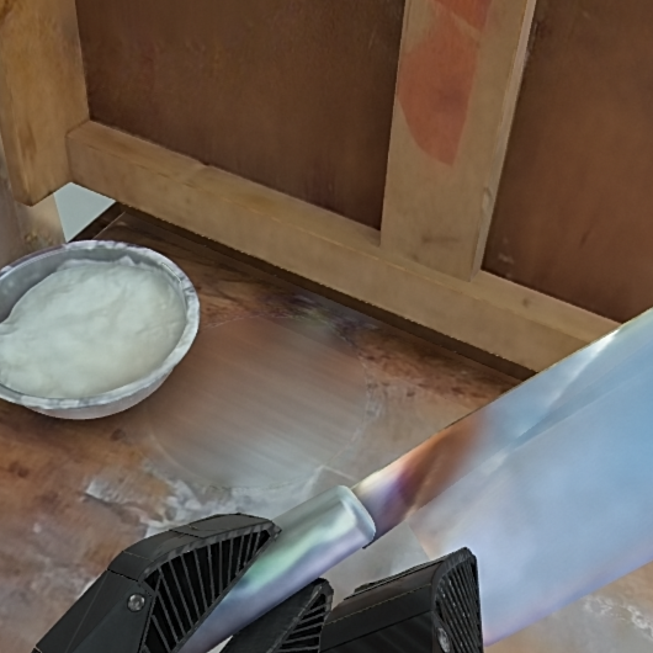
The camera sees the grey bowl @ (14, 286) at a depth of 63.3 cm.
Judging by eye, the spot at (312, 598) is 28.5 cm from the camera.
Relative to the camera, the spot at (325, 352) sits at a depth of 65.0 cm.
From the lens, the spot at (237, 647) is about 28.9 cm away.
The camera is separated from the spot at (534, 202) by 53.0 cm.
